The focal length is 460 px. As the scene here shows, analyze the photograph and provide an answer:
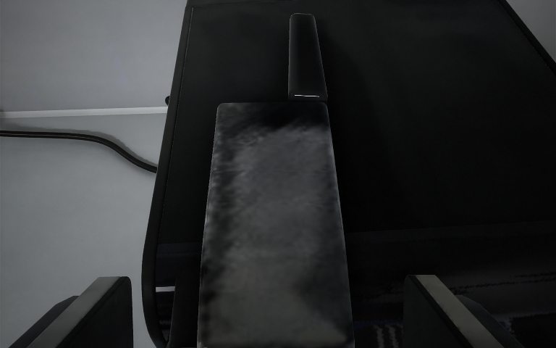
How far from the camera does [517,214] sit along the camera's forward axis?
0.473 ft

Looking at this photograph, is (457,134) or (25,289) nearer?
(457,134)

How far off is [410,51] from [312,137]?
0.292ft

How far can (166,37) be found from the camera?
0.49 m

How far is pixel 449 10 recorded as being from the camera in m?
0.24

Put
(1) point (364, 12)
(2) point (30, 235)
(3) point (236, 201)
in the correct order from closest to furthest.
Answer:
(3) point (236, 201)
(1) point (364, 12)
(2) point (30, 235)

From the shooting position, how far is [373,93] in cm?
19.0

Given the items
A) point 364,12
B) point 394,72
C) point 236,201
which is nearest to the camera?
point 236,201

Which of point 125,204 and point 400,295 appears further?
point 125,204

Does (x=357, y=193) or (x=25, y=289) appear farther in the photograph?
(x=25, y=289)

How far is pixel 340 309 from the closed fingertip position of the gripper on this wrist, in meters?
0.02

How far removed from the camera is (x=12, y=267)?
0.42 m

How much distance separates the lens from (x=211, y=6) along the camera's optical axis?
25.1 cm

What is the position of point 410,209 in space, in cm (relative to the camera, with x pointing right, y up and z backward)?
(4.3, -1.2, -14.8)

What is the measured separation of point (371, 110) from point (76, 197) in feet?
1.26

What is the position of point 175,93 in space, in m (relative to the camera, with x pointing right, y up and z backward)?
(-0.044, 0.035, -0.197)

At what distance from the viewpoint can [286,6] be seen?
0.25 m

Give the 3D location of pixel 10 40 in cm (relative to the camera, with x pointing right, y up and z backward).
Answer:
(-28.7, 14.3, -49.0)

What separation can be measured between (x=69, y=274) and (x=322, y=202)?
0.35m

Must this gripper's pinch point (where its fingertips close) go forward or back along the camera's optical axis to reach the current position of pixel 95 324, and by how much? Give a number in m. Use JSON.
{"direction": "back", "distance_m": 0.028}

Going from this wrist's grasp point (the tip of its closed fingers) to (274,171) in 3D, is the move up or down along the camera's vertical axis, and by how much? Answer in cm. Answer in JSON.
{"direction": "up", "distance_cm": 3.3}

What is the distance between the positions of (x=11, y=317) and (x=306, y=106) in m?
0.35

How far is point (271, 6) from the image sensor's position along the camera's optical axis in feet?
0.81

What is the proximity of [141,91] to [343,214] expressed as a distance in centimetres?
44.9

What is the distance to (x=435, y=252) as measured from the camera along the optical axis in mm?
138

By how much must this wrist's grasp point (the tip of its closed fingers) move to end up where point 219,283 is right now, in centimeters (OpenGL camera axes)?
(-1.3, 0.4, -0.6)

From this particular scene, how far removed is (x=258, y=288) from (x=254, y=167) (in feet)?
0.13
